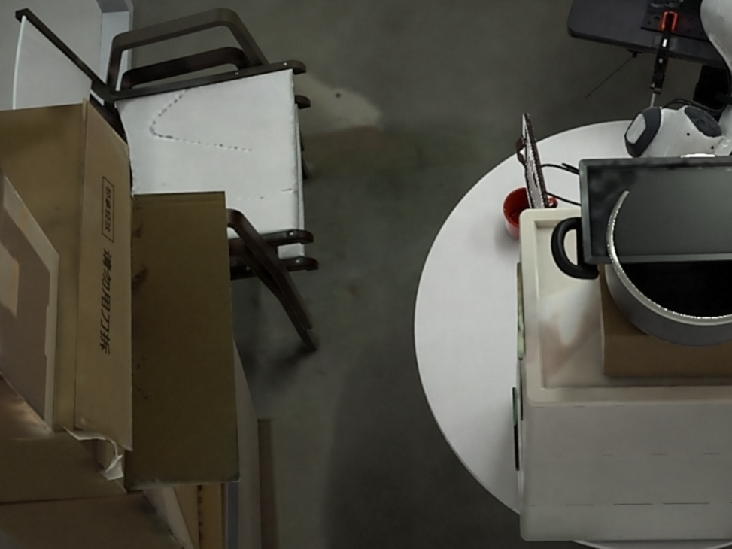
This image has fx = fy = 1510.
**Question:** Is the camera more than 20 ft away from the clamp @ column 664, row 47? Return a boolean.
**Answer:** False

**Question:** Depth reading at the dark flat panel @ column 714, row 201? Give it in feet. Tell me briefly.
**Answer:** Around 6.3 ft.

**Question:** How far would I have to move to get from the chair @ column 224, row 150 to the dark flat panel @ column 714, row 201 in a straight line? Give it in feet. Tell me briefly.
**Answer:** Around 5.7 ft.

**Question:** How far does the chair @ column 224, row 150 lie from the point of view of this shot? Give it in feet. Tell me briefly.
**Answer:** Roughly 11.4 ft.

